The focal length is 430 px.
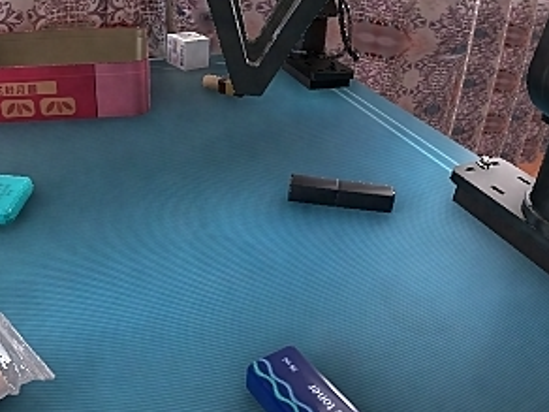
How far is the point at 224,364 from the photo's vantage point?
0.688 ft

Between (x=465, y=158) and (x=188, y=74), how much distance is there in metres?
0.39

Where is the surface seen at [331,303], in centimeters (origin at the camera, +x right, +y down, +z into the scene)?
(3.3, 5.9, 24.9)

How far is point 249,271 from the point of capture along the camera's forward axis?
26.9 centimetres

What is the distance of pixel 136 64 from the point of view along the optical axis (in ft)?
1.37

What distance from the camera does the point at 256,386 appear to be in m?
0.18

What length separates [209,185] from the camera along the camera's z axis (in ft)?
1.14

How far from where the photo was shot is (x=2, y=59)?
515mm

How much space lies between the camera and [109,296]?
238 millimetres

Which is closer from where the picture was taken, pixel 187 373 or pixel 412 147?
pixel 187 373

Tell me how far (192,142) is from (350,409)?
0.991ft

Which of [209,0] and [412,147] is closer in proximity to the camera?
[209,0]

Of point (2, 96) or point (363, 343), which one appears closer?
point (363, 343)

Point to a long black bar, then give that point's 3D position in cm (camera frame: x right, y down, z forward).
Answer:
(378,196), at (7.9, -0.6, 32.1)

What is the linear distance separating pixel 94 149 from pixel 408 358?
0.32m

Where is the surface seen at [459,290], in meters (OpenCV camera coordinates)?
(0.117, 0.059, 0.258)

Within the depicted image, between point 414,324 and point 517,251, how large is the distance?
119 millimetres

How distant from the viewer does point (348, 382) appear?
0.667 feet
